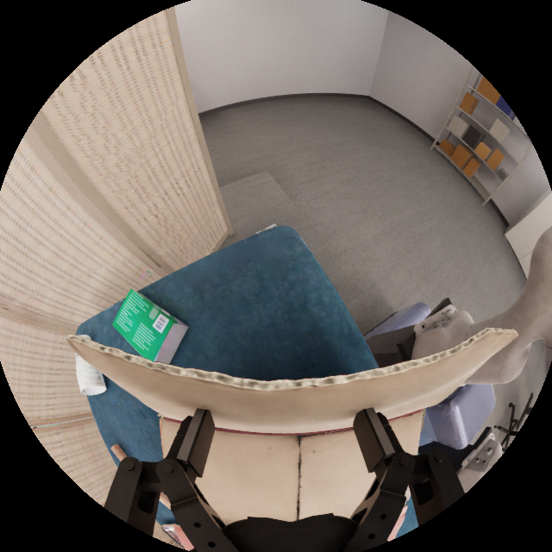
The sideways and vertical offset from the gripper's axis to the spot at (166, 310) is 245 mm to the left and 54 mm down.
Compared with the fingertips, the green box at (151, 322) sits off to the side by 249 mm to the left.
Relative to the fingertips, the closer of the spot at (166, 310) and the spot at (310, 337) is the spot at (310, 337).
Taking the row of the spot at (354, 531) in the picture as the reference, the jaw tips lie above it.
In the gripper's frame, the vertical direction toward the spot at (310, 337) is down.
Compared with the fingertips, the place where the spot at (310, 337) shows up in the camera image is higher.
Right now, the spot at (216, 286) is 340 mm from the gripper tips.
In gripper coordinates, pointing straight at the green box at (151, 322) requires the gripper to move down.
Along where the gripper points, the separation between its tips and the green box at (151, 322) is 225 mm.
